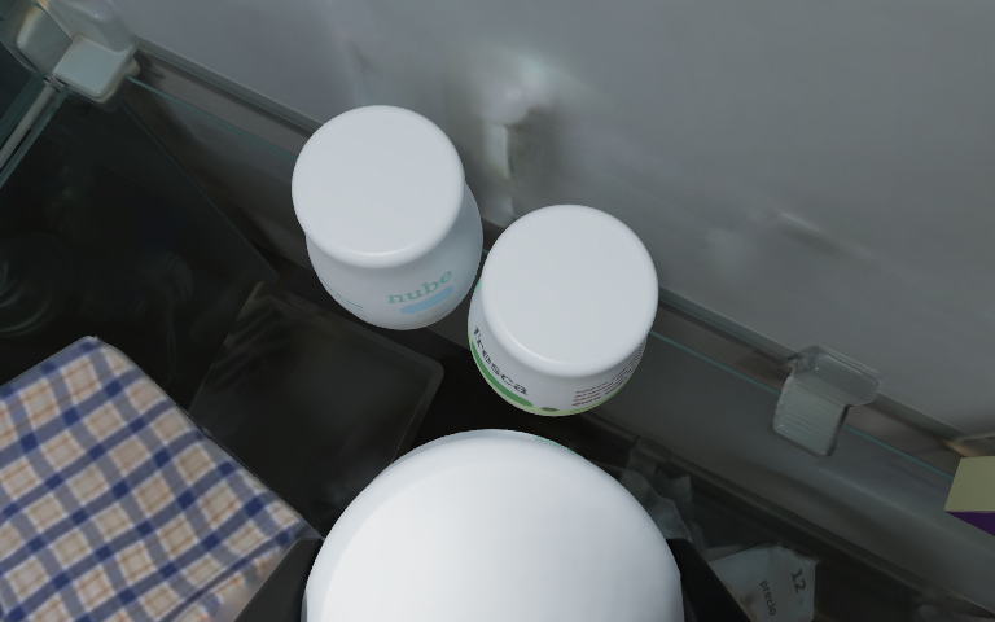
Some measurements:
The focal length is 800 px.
Question: For my lab report, what is the width of the white roll-on bottle @ (566, 334)? Answer in cm. Reply in plain English.
Answer: Around 4.5 cm across.

